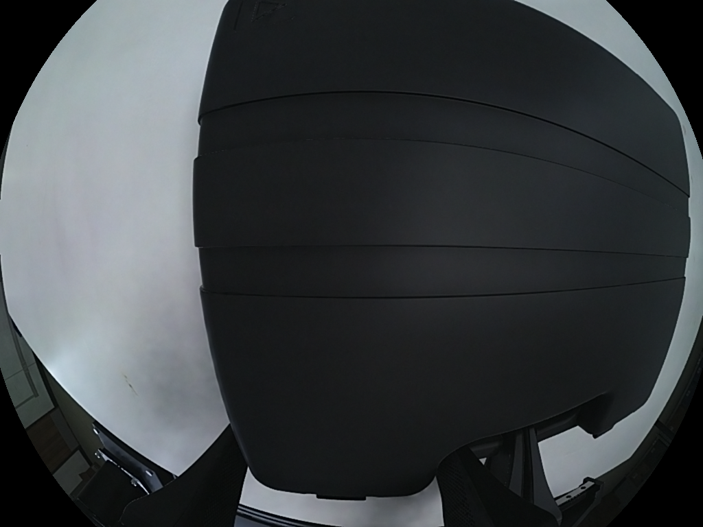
### Give an estimate of the distance between the point at x=303, y=431 and the black carrying case at x=434, y=173.
(1) 59 millimeters (2) 118 millimeters (3) 41 millimeters (4) 83 millimeters
4

### Give an estimate of the distance between the point at x=575, y=371 and the point at x=373, y=1.
(1) 275 millimeters (2) 37 millimeters (3) 141 millimeters (4) 73 millimeters
3

### Give an estimate of the distance between the point at x=559, y=239 and the point at x=519, y=54.
(1) 27 millimeters (2) 12 millimeters (3) 127 millimeters (4) 58 millimeters
4

### Give an estimate of the distance between the point at x=204, y=342 and the point at x=147, y=448.
(1) 106 millimeters (2) 53 millimeters (3) 211 millimeters (4) 421 millimeters
3

### Which has the lower depth value, the point at x=575, y=371 or the point at x=204, y=342?
(1) the point at x=575, y=371 (2) the point at x=204, y=342
1

### Has the black carrying case at x=434, y=173 got more than 110 millimeters of space between it and the camera?
(1) Yes (2) No
2

### In this picture, how far from the camera is the point at x=303, y=431?
(1) 67 millimeters (2) 31 millimeters
1

